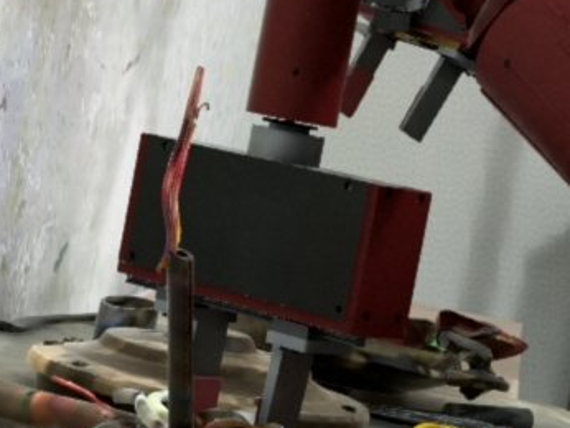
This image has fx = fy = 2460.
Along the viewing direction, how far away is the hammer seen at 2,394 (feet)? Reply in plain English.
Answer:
I'd say 4.6 ft.
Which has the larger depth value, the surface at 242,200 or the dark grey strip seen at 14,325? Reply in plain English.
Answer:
It would be the dark grey strip seen at 14,325.
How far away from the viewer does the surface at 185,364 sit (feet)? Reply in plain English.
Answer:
Depth: 3.6 ft.
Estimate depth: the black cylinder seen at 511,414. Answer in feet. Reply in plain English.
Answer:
The depth is 5.9 ft.
